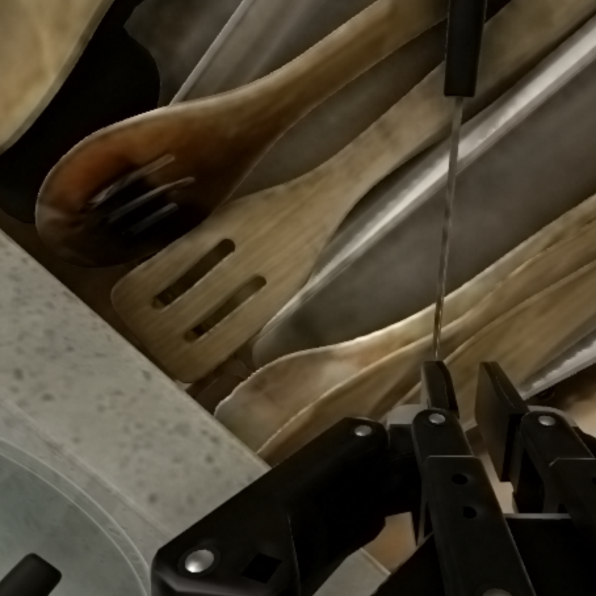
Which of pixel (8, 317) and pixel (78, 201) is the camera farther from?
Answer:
pixel (78, 201)
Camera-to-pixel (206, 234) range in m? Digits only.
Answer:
0.236
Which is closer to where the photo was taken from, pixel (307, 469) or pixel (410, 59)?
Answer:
pixel (307, 469)
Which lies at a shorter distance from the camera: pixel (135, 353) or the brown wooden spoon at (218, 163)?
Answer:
pixel (135, 353)
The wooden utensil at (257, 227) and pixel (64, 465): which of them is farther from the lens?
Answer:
wooden utensil at (257, 227)
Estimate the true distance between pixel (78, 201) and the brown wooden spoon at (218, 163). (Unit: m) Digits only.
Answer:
0.062
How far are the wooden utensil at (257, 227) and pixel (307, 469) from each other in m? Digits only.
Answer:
0.143
